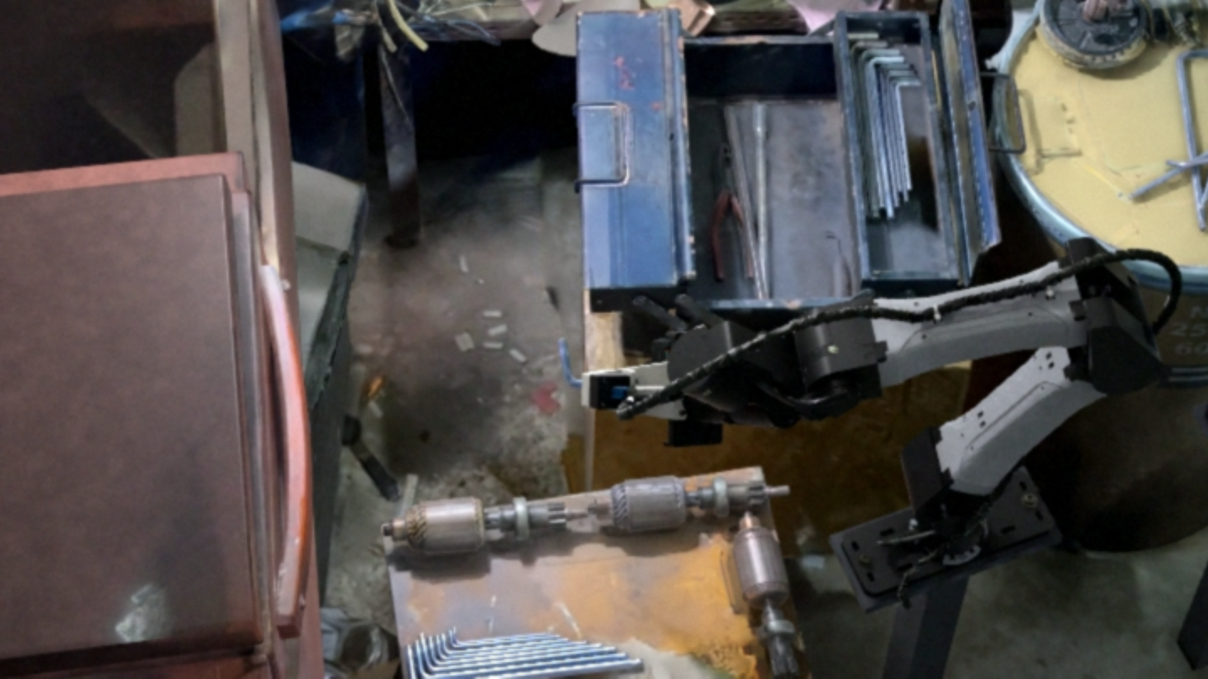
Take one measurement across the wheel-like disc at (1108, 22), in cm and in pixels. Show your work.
Actual size ~ 12.7 cm
Endpoints: (1033, 22), (1150, 22)
Size in the image = 1150 - 1033 = 117 px
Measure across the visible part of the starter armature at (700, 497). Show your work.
Actual size ~ 20.7 cm
Endpoints: (588, 509), (789, 489)
Size in the image = sqrt((789 - 588)**2 + (509 - 489)**2) = 202 px
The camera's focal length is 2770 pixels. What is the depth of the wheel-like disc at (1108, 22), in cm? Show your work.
Distance from the camera = focal length * actual size / size in the image = 2770 * 12.7 / 117 = 300.7 cm
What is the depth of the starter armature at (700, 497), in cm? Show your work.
Distance from the camera = focal length * actual size / size in the image = 2770 * 20.7 / 202 = 283.9 cm
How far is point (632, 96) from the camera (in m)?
2.934
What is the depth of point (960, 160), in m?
2.926
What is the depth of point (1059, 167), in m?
2.887
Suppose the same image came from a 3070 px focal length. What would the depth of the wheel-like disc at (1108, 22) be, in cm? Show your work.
Distance from the camera = focal length * actual size / size in the image = 3070 * 12.7 / 117 = 333.2 cm
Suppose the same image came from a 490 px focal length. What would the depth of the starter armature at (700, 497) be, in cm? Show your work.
Distance from the camera = focal length * actual size / size in the image = 490 * 20.7 / 202 = 50.2 cm
